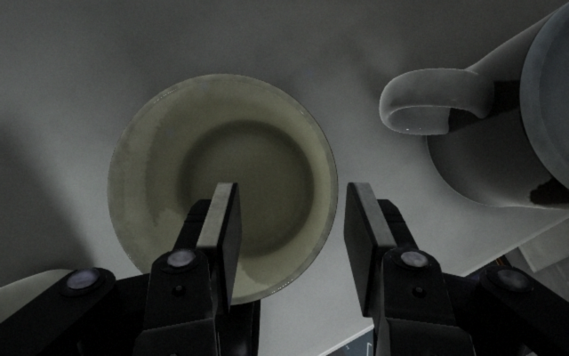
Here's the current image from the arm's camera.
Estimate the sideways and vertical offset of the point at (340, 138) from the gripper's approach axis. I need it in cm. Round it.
3 cm right / 2 cm down

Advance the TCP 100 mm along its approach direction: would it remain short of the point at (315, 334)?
No

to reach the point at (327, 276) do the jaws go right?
Yes

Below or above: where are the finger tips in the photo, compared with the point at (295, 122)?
Below

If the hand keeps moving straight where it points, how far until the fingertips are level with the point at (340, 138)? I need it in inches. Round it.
5 in

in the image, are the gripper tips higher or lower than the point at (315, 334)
Higher

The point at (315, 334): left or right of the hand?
Right

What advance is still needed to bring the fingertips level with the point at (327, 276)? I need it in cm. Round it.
8 cm

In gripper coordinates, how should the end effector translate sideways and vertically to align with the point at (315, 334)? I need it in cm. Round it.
2 cm right / 12 cm down

